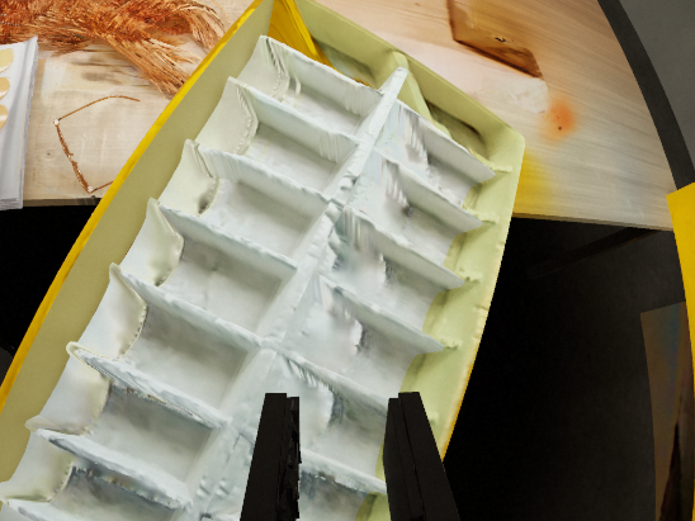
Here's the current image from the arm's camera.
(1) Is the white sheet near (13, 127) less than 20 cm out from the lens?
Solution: no
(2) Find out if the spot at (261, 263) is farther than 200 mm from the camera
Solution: yes
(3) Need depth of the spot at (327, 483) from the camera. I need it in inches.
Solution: 16.8 in
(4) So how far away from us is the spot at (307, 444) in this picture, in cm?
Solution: 43.0 cm
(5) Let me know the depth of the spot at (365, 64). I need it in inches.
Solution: 21.8 in
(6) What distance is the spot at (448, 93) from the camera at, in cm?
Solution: 55.4 cm
